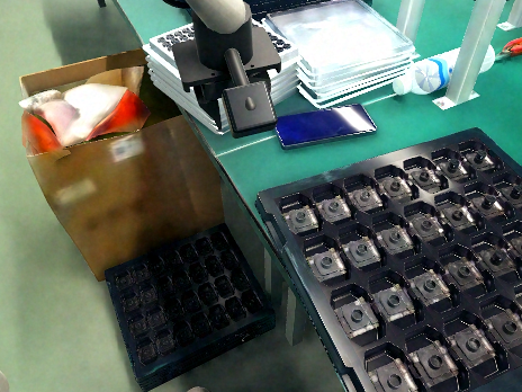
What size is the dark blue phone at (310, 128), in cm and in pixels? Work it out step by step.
Actual size ≈ 17.4 cm
Opposite edges: (275, 134), (371, 118)
Size in pixels = √((371 − 275)² + (134 − 118)²) = 97 px
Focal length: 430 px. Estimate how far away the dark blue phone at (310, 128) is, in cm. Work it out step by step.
Distance = focal length × actual size / size in pixels = 430 × 17.4 / 97 = 77.1 cm
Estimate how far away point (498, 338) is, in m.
0.494
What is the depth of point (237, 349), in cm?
125.1
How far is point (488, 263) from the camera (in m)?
0.560
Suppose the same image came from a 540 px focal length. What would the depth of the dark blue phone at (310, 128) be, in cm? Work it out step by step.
Distance = focal length × actual size / size in pixels = 540 × 17.4 / 97 = 96.9 cm
